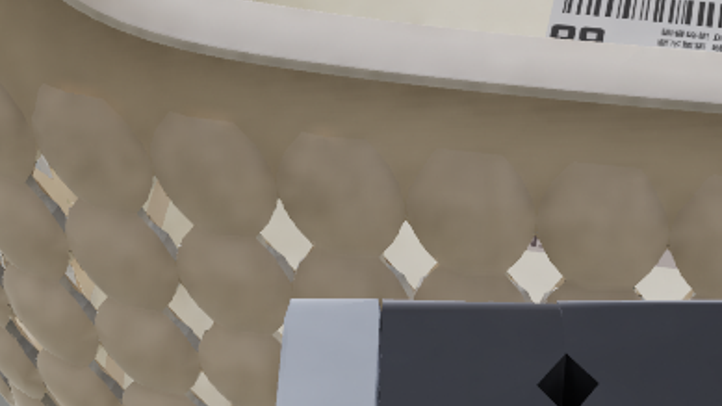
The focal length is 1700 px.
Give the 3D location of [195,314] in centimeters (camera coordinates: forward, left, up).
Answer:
(29.5, 2.8, -1.9)

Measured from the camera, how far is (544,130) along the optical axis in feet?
0.49

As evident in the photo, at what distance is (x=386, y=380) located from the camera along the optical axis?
8.4 centimetres

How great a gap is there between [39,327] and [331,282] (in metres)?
0.04

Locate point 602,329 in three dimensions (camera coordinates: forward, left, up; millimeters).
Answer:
(87, -12, -6)

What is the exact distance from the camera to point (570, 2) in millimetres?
342

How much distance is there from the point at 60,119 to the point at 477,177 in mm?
41

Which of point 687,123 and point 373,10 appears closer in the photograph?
point 687,123

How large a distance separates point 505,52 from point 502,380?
0.06 meters

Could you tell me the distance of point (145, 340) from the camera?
19.0cm

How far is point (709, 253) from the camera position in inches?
6.13

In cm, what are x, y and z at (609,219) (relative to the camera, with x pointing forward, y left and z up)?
(15.5, -2.3, -0.2)

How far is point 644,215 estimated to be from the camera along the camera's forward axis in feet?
0.51

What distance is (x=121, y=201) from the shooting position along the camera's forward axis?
0.17m

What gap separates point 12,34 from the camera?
160mm

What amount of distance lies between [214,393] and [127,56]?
132 mm

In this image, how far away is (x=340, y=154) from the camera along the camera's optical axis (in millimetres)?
157
